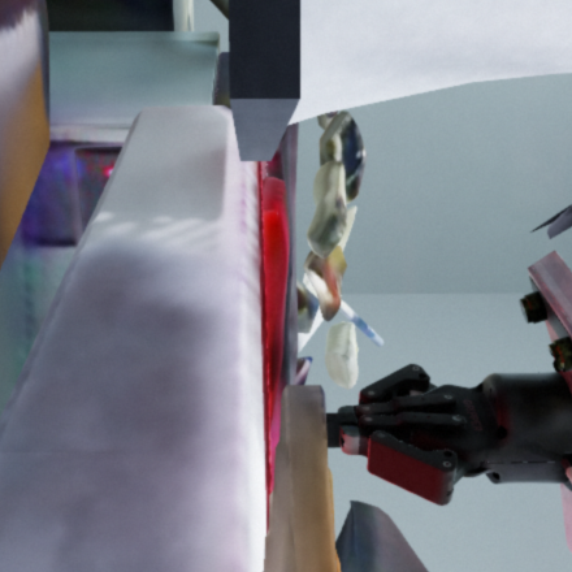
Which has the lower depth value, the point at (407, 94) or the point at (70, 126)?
the point at (407, 94)
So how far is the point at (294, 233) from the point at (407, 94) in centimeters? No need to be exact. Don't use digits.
thirty-eight centimetres
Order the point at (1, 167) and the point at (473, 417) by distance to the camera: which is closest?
the point at (473, 417)
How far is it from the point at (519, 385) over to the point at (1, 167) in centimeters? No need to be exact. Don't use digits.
forty-five centimetres
